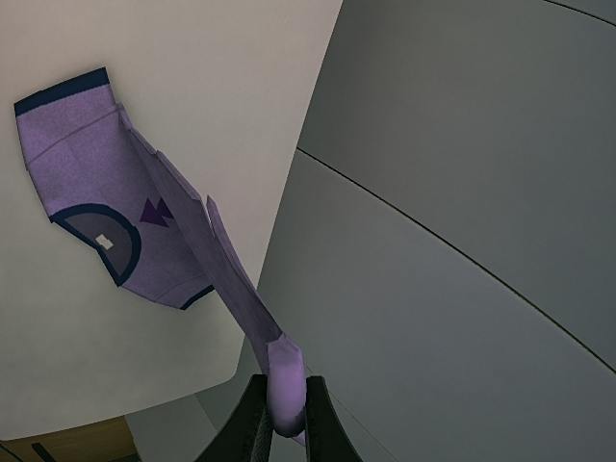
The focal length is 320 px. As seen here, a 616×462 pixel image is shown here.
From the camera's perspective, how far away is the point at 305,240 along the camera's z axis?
2.227 feet

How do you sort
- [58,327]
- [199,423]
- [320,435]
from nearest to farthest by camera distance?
[320,435] → [58,327] → [199,423]

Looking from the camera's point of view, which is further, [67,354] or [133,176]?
[67,354]

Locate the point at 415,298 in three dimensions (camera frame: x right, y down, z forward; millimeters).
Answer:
(180, 114, 504)

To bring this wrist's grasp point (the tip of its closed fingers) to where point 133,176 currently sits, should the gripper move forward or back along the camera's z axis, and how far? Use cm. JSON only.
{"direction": "forward", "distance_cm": 21.8}

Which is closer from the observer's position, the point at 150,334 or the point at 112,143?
the point at 112,143

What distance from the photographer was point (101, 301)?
39.6cm

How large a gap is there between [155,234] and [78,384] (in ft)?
1.180

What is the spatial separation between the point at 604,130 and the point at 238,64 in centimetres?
47.1

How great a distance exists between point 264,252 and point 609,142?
0.571 meters

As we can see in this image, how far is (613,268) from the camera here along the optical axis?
27.3cm

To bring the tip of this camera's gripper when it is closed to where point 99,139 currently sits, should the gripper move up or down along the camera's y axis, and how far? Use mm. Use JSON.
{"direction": "up", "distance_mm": 159}

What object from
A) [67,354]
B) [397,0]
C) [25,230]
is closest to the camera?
[25,230]

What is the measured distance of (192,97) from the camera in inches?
13.29

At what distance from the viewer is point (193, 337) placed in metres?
0.571

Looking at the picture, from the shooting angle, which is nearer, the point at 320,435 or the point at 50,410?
the point at 320,435

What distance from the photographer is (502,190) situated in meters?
0.386

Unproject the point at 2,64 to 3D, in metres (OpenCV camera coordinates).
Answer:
(-0.296, -0.162, 0.173)

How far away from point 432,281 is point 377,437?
1.137 ft

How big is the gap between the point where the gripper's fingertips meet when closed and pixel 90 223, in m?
0.348

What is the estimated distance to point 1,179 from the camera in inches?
8.95

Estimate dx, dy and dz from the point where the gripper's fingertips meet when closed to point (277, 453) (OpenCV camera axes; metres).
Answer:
(-0.073, 0.529, 0.588)

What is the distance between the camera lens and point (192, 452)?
85.1 centimetres

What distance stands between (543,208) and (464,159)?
138 mm

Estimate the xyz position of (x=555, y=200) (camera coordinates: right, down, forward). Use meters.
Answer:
(0.327, -0.040, 0.329)

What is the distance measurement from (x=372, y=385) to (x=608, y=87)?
2.045 ft

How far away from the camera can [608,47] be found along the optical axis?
0.219 meters
